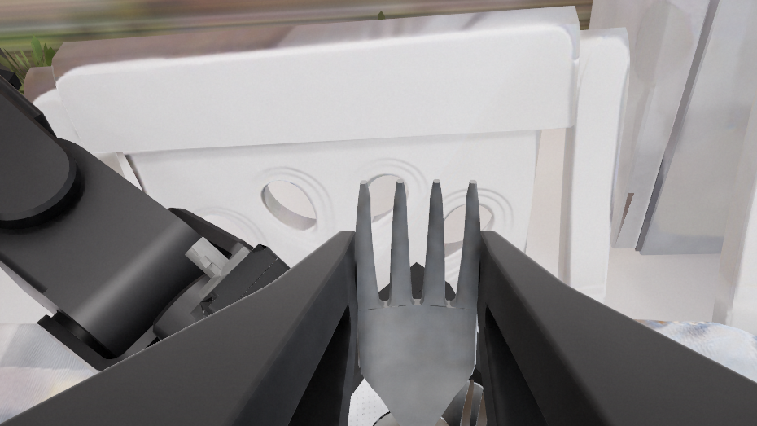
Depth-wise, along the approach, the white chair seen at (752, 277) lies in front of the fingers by 26 cm.
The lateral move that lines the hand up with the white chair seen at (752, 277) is 25 cm to the right.
